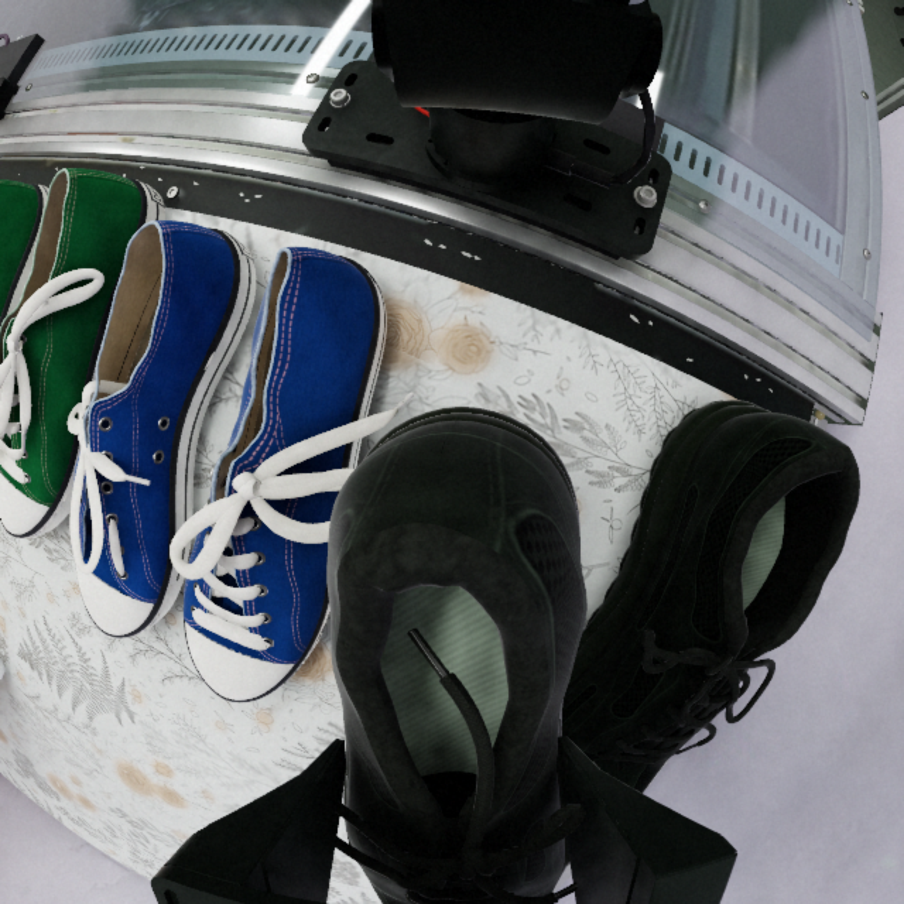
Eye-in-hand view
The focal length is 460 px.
How far is the blue shoe at pixel x=321, y=307 displaced sideways from the gripper fingers? I need it in centimeters.
Answer: Centering the tool tip on the blue shoe at pixel x=321, y=307 calls for a sideways translation of 5.5 cm to the left.
camera image wise should i go up or down to be aiming at the blue shoe at pixel x=321, y=307
Answer: In the gripper's camera frame, the direction toward the blue shoe at pixel x=321, y=307 is up.
Teleop check — nudging the hand 4.9 cm forward, would it still be short of the blue shoe at pixel x=321, y=307? Yes or no?
Answer: No.
